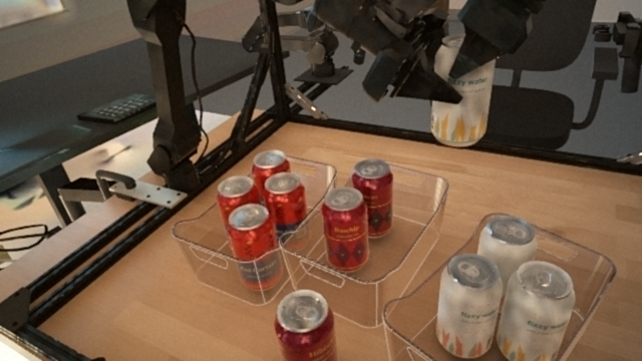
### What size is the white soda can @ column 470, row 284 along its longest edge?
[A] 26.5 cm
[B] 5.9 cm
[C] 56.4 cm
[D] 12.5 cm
[D]

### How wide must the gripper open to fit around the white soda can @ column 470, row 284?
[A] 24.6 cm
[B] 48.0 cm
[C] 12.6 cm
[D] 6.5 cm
[D]

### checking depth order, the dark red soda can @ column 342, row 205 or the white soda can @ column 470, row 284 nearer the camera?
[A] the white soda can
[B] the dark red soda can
[A]

